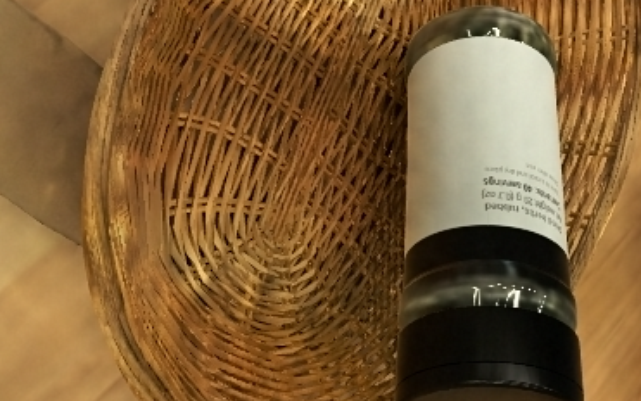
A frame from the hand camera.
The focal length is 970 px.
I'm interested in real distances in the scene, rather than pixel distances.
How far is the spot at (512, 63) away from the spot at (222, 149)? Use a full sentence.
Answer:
The estimated distance from the spot at (222, 149) to the spot at (512, 63) is 8.9 cm.
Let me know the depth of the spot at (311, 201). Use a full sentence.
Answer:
The photo places the spot at (311, 201) at a depth of 30.3 cm.
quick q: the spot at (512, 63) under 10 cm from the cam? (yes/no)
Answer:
no
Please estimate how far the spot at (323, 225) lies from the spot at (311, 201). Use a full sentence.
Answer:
A string stretched from the spot at (323, 225) to the spot at (311, 201) would measure 1.5 cm.
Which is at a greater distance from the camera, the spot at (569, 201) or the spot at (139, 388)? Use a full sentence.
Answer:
Between the spot at (569, 201) and the spot at (139, 388), the object deeper in the scene is the spot at (569, 201).
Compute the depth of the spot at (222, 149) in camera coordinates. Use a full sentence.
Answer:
From the viewpoint of this photo, the spot at (222, 149) is 29.1 cm away.
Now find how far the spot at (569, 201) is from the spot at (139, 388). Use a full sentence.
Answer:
A string stretched from the spot at (139, 388) to the spot at (569, 201) would measure 15.4 cm.
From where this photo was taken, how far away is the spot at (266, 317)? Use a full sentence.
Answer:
The camera sees the spot at (266, 317) at a depth of 29.3 cm.
